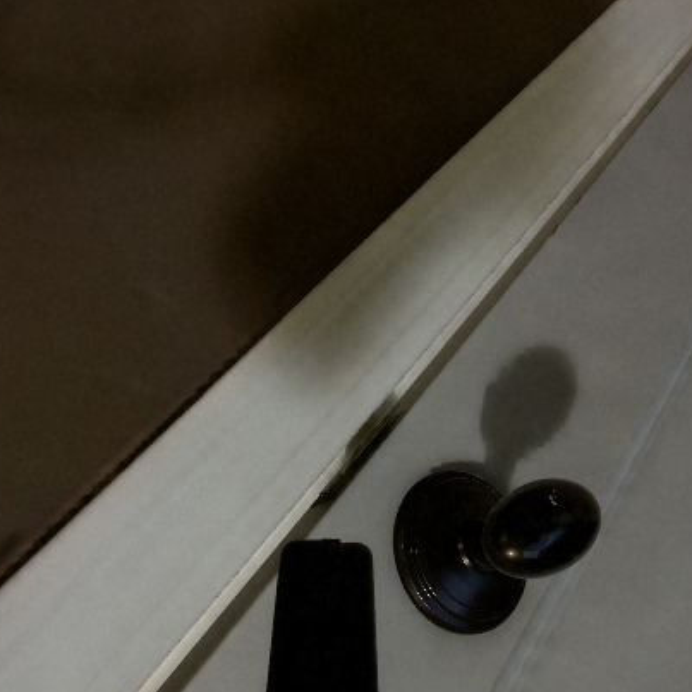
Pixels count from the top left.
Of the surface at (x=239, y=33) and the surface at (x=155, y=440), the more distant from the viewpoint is the surface at (x=239, y=33).
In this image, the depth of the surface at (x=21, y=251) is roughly 337 mm.
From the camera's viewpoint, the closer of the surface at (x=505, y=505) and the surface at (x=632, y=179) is the surface at (x=505, y=505).
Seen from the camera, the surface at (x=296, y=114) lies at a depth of 429 mm.
